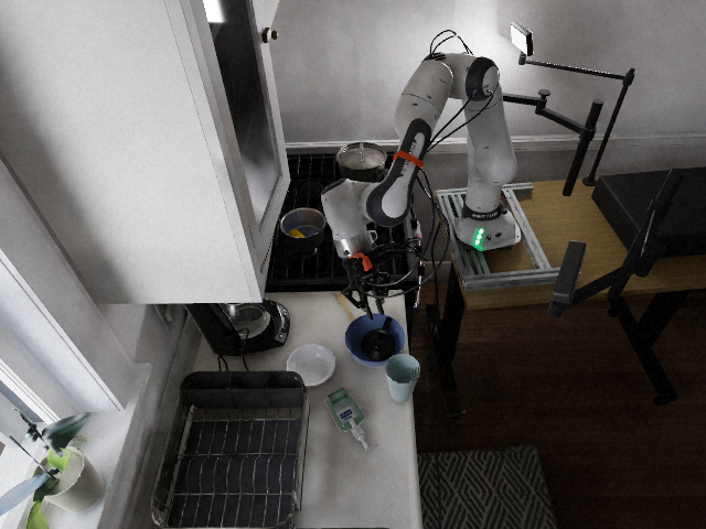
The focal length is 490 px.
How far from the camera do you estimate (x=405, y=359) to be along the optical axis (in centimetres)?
129.2

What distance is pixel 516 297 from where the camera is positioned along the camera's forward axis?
5.243ft

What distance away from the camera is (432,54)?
123.8 centimetres

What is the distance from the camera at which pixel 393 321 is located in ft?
4.739

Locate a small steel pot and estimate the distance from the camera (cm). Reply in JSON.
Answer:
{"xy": [301, 223], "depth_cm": 176.2}

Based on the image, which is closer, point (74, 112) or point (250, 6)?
point (74, 112)

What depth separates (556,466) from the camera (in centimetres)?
207.9

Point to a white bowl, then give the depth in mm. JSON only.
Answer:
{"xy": [322, 365], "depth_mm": 1411}

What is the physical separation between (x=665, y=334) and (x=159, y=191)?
262.7 cm

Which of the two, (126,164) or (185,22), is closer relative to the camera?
(185,22)

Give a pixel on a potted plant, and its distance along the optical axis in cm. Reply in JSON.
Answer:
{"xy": [57, 485], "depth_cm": 84.8}

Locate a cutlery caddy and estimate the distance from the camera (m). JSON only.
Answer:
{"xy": [285, 395], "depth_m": 1.221}

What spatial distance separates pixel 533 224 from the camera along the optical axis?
6.026 ft

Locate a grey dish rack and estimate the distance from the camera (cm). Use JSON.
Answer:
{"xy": [163, 489], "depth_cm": 110.7}

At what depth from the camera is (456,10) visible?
5.850 feet

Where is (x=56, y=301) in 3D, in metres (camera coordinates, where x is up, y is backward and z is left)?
(-0.062, -0.823, 0.493)

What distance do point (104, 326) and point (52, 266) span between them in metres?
0.196

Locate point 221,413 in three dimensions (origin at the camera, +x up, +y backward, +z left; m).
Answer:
(-0.389, -1.283, 0.343)

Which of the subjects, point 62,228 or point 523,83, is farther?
point 523,83

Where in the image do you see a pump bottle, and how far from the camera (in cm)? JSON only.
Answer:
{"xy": [346, 412], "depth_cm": 126.5}

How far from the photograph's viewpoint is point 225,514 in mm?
1134

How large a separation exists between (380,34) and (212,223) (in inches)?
52.67

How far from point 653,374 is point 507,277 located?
112.2 centimetres
